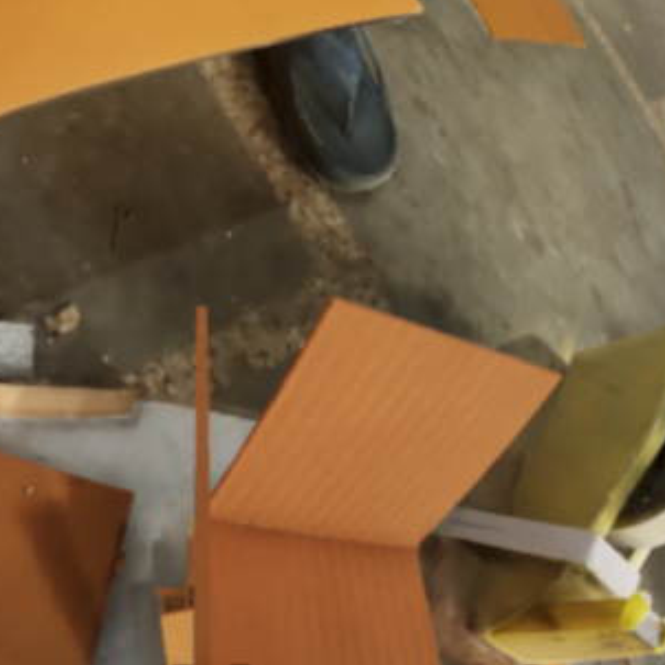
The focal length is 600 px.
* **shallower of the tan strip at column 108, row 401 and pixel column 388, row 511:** pixel column 388, row 511
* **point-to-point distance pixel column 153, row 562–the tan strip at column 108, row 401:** 4.4 inches
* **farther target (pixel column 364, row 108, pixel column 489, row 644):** pixel column 364, row 108
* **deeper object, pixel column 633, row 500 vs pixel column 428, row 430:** pixel column 633, row 500
